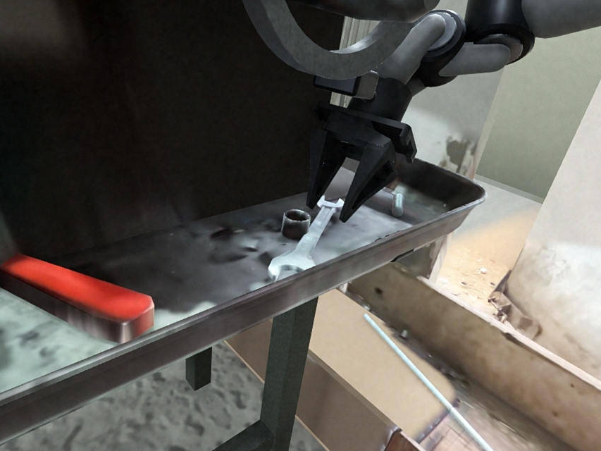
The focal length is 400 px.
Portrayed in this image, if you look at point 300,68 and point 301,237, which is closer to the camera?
point 300,68

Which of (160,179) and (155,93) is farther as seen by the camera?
(160,179)

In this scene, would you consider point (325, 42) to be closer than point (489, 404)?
Yes

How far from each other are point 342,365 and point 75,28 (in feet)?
3.19

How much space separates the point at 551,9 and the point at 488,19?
47mm

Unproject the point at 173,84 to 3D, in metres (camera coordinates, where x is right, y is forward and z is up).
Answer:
(-0.103, 0.321, 0.114)

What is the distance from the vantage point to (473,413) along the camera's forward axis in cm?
98.8

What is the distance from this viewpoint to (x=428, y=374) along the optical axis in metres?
1.07

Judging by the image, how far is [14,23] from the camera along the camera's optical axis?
0.774 ft

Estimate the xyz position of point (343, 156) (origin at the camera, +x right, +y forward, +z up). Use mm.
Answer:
(47, 456, 78)

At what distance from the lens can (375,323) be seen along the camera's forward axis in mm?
1200

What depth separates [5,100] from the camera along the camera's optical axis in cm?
24.9

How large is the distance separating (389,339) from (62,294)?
1.02 meters

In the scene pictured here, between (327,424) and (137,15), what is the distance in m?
0.80

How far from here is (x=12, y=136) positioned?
259 mm

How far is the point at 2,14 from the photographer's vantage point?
0.755 feet

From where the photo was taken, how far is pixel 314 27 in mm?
394
